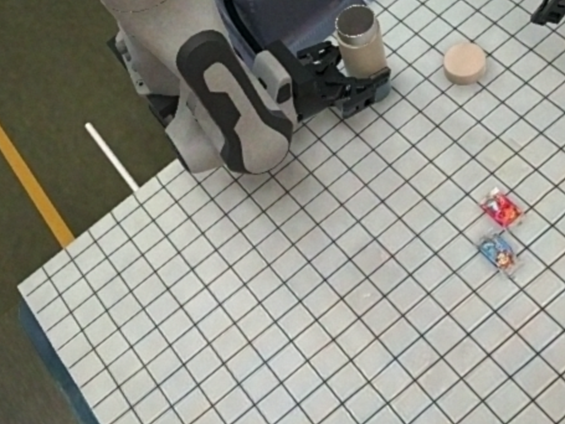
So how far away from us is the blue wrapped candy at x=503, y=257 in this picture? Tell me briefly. Approximately 104.3 cm.
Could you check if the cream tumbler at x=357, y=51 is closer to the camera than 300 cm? Yep
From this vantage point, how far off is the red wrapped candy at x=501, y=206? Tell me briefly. Depth: 107.4 cm.
